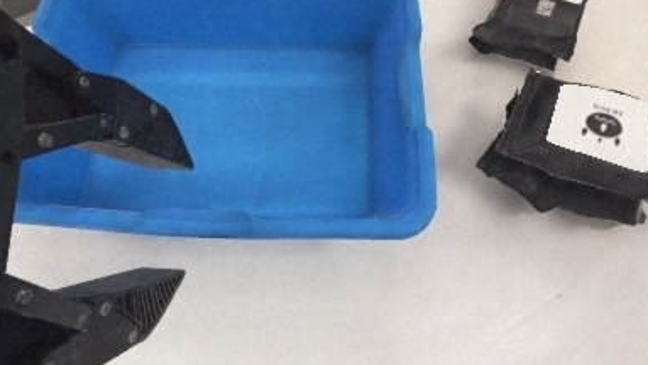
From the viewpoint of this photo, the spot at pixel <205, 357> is 25.4 cm away.
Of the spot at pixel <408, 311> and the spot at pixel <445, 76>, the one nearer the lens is the spot at pixel <408, 311>.
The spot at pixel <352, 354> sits 26.2 cm from the camera.
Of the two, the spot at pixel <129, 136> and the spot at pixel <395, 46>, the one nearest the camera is the spot at pixel <129, 136>.
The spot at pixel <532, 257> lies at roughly 29.5 cm from the camera.
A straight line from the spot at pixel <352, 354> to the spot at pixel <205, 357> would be 11.5 cm long.
